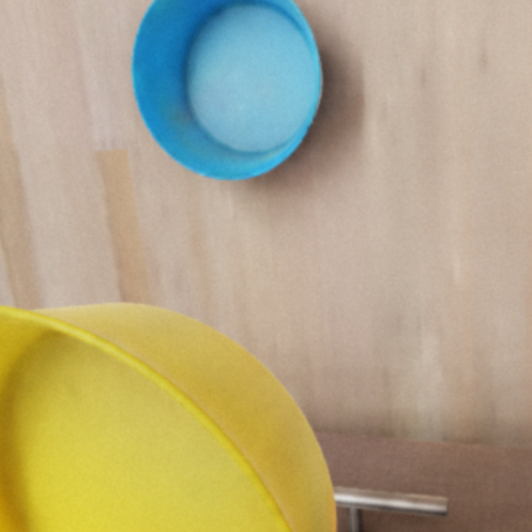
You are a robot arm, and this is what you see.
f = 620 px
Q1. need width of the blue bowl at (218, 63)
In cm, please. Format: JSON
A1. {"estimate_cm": 11.6}

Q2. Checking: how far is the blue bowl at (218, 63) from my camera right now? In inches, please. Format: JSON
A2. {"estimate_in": 15.6}

